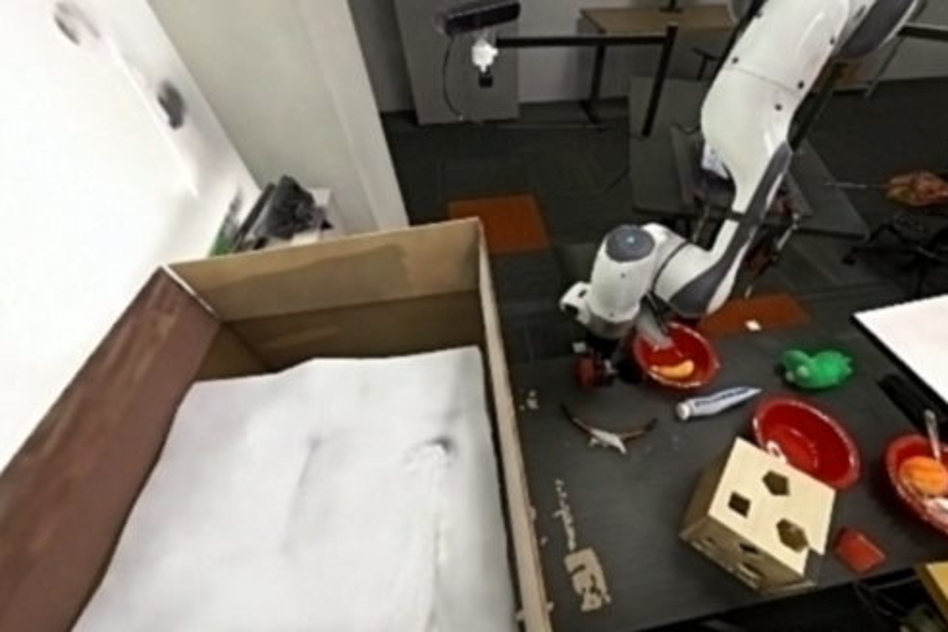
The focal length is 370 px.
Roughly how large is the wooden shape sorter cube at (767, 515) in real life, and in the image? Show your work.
True span ~ 19.7 cm
Edge pixels: (735, 575), (794, 468)
Span in pixels = sqrt((794 - 735)**2 + (575 - 468)**2) = 122 px
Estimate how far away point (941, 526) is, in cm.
58.9
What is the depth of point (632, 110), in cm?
127.0
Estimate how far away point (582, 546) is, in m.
0.615
